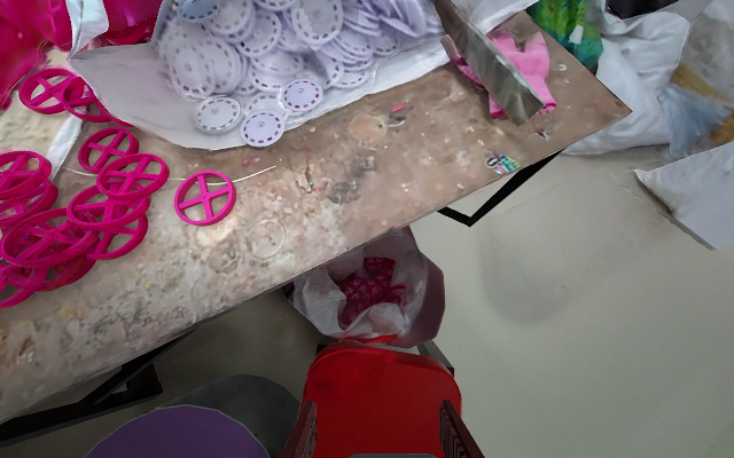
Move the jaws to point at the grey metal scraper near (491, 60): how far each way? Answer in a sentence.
It needs 0.133 m to the right and 0.304 m up.
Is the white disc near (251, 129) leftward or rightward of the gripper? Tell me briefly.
Easy: left.
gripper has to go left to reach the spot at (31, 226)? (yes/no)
yes
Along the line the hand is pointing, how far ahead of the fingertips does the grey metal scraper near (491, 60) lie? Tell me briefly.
0.114 m ahead.
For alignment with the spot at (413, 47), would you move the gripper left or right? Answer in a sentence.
I'm going with right.
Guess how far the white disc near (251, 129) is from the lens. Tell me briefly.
Estimated at 0.269 m.
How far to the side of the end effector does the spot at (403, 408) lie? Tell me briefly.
Maybe 0.057 m to the right.
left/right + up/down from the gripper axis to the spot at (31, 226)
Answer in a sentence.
In the gripper frame, pointing the fingers straight at the spot at (31, 226) calls for a shift of 0.328 m to the left and 0.114 m up.
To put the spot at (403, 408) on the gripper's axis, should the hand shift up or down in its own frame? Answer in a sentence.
In the gripper's own frame, the vertical direction toward the spot at (403, 408) is down.
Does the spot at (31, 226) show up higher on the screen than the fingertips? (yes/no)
Yes.
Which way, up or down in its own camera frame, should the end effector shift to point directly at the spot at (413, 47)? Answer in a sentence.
Nudge it up.
